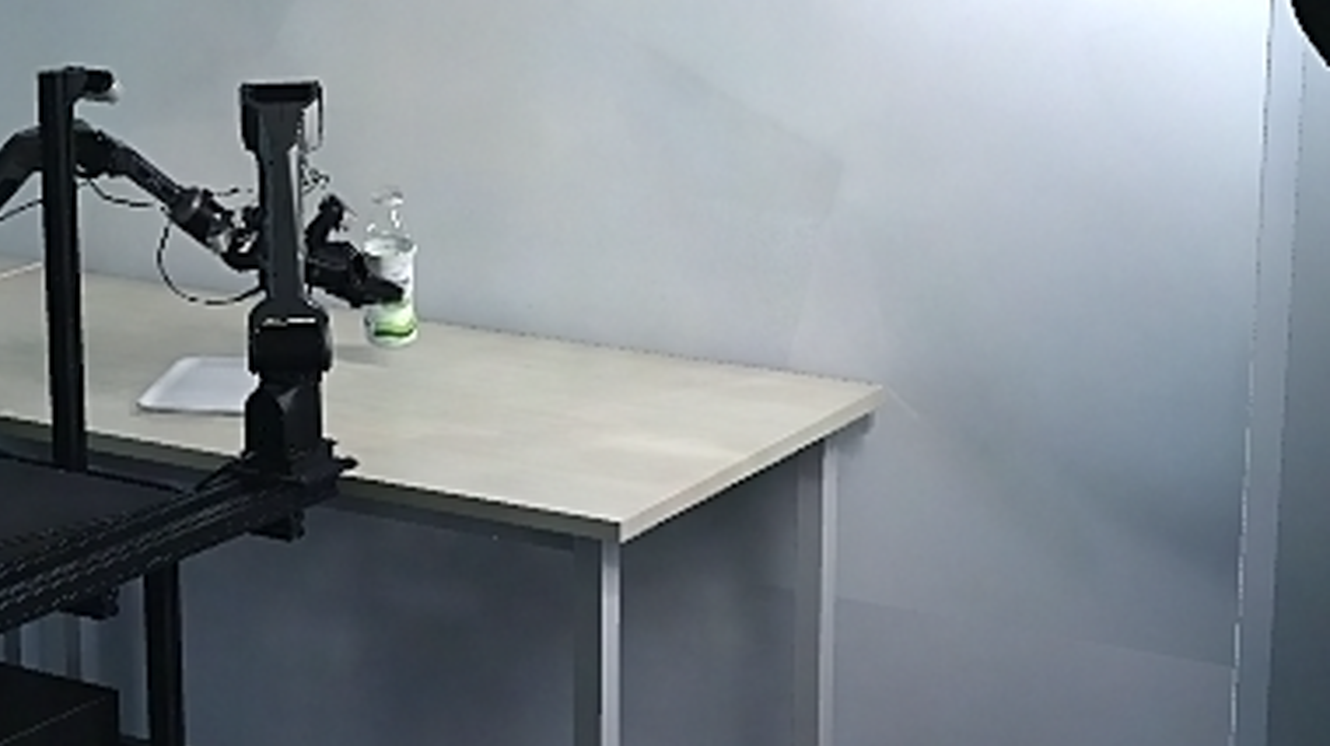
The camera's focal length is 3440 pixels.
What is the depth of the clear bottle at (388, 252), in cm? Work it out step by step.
Physical span ≈ 22.5 cm
Endpoints: (388, 182), (388, 350)
Apparent span = 350 − 182 = 168 px
Distance from the camera = focal length × physical span ÷ apparent span = 3440 × 22.5 ÷ 168 = 460.7 cm
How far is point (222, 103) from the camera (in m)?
4.974
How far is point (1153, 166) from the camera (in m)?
4.227
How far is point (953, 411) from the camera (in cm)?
445.1
